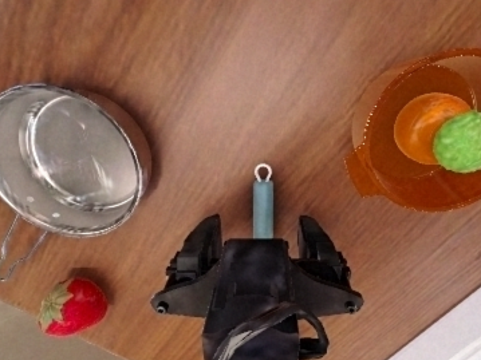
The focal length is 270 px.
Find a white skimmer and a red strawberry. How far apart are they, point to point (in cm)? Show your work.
White skimmer: pixel (265, 229), depth ≈ 18.5 cm
Red strawberry: pixel (70, 316), depth ≈ 19.3 cm
Gap across the image ≈ 15.2 cm
Depth gap = 19.3 - 18.5 = 0.8 cm
Total distance = √(gap across the image² + depth gap²) = √(15.2² + 0.8²) = 15.2 cm
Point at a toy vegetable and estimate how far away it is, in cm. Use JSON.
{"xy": [456, 127], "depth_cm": 12.9}
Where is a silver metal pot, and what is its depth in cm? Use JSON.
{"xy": [42, 153], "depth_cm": 18.8}
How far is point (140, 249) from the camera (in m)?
0.214
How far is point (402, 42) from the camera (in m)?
0.157
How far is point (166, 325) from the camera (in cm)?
24.2
